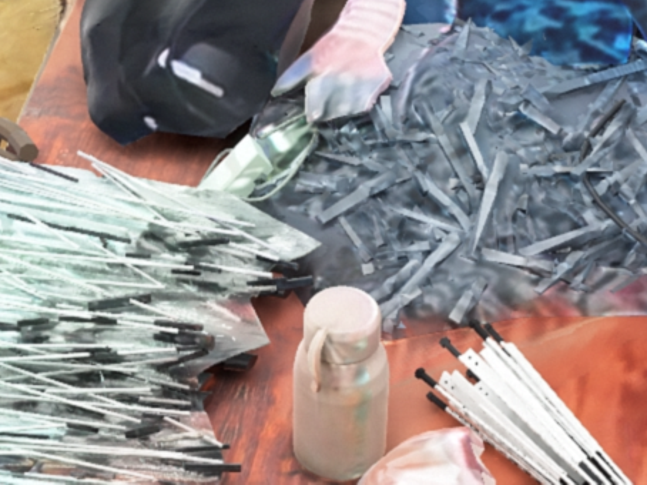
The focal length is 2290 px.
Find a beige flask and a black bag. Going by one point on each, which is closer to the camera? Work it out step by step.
Beige flask: pixel (338, 428), depth ≈ 167.0 cm
Black bag: pixel (148, 14), depth ≈ 201.7 cm
Compare the depths: 167.0 < 201.7
Answer: beige flask
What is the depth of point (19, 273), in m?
1.792
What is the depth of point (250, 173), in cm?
191.7
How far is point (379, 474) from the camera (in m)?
1.625
